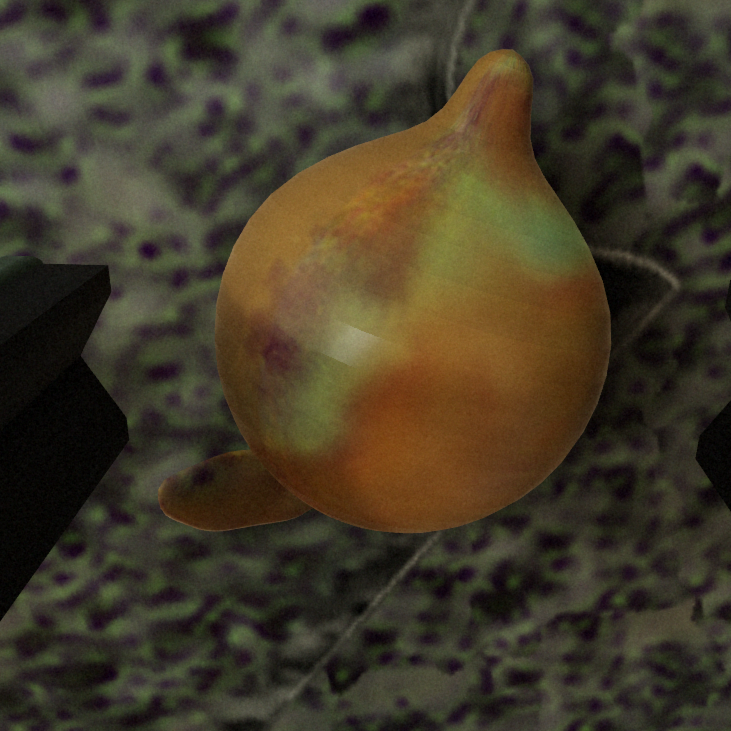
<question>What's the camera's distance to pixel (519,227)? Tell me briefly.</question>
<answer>The estimated depth of pixel (519,227) from the camera is 9.0 cm.</answer>
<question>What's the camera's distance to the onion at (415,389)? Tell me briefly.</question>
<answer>The estimated depth of the onion at (415,389) from the camera is 8.5 cm.</answer>
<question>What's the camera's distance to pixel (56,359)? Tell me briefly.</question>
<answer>The estimated depth of pixel (56,359) from the camera is 8.4 cm.</answer>
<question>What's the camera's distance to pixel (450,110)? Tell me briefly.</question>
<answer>The estimated depth of pixel (450,110) from the camera is 9.9 cm.</answer>
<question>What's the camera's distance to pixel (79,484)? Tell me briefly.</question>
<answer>The estimated depth of pixel (79,484) from the camera is 8.4 cm.</answer>
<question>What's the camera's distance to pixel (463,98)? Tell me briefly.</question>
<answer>The estimated depth of pixel (463,98) from the camera is 9.8 cm.</answer>
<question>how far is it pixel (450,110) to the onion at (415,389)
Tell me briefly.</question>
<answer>The Euclidean distance from pixel (450,110) to the onion at (415,389) measures 3.5 cm.</answer>
